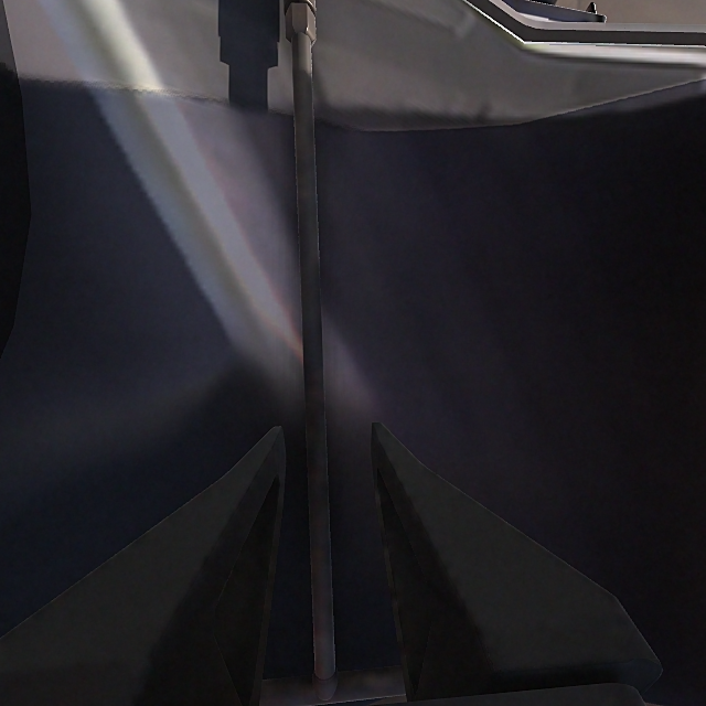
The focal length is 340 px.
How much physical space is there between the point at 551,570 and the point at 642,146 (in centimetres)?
21.2

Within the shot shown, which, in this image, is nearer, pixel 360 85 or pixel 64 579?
pixel 64 579

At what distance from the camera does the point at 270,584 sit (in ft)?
0.29

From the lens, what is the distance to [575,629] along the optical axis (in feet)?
0.12

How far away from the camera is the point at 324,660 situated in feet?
0.41

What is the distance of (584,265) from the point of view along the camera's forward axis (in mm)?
165

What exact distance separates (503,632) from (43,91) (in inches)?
7.54

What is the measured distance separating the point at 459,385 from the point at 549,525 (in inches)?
3.10

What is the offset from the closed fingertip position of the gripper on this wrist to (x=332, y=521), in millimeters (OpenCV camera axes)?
(0, 44, 32)

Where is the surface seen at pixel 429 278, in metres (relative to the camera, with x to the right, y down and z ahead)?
(0.036, -0.035, 0.158)

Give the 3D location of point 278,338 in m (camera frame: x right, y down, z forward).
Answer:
(-0.031, -0.006, 0.141)

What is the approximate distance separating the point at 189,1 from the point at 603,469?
0.878 ft

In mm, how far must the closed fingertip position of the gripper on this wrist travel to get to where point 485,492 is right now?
96

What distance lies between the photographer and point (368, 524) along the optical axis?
14.9 cm

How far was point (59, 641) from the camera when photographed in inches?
1.46

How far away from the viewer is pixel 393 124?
0.15 meters

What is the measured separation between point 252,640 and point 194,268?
0.12 meters

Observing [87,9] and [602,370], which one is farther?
[602,370]

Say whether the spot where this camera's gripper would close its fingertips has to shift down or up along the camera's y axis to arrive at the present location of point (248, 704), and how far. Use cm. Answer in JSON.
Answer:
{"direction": "down", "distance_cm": 4.4}

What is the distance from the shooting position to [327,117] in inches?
5.80

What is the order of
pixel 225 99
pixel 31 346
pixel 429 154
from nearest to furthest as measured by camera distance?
pixel 31 346
pixel 225 99
pixel 429 154

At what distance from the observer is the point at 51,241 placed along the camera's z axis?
11.8cm

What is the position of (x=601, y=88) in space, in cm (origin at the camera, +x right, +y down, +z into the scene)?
(12.4, -13.2, 16.8)

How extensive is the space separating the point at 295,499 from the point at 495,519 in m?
0.10

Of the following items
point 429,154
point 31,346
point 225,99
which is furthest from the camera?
point 429,154

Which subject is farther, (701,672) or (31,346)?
(701,672)

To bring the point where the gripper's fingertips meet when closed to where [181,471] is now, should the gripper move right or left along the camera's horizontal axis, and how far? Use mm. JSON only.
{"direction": "left", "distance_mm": 58}
